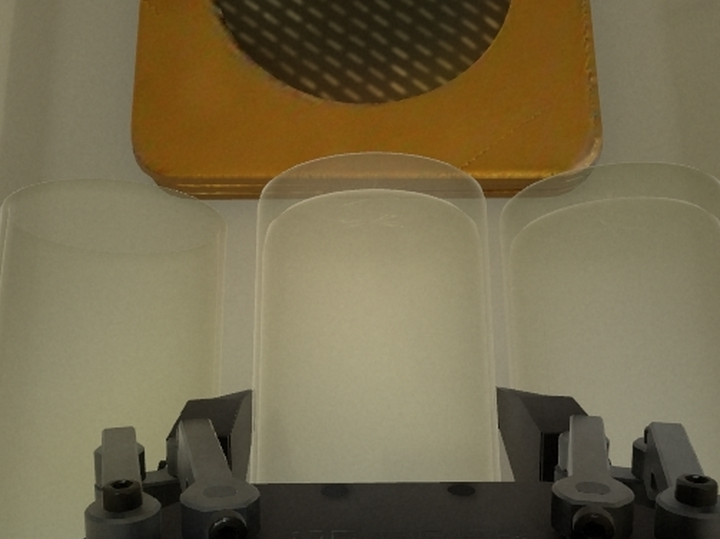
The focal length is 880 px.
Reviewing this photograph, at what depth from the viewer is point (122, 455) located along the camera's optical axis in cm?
13.7

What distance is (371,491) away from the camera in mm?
139

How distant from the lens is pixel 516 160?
272 millimetres

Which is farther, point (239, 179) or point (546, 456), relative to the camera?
point (239, 179)

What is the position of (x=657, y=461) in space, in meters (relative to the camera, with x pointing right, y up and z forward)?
(0.047, -0.030, 0.140)

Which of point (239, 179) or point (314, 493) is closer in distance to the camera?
point (314, 493)

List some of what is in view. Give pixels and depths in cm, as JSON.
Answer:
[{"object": "wooden coaster", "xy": [188, 186], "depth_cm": 27.5}]

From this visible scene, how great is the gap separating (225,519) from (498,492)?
0.152ft

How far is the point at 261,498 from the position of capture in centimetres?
13.6

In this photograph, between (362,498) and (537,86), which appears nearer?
(362,498)

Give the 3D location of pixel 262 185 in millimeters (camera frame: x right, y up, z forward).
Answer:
(-30, 26, 275)

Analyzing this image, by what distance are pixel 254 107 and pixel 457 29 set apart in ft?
0.233

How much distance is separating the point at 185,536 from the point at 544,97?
7.91 inches

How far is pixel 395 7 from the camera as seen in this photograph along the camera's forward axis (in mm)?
289

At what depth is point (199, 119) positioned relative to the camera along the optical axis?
273 millimetres

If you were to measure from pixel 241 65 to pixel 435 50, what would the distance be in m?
0.062

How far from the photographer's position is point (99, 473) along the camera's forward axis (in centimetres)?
15.8

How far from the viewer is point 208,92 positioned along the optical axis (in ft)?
0.906
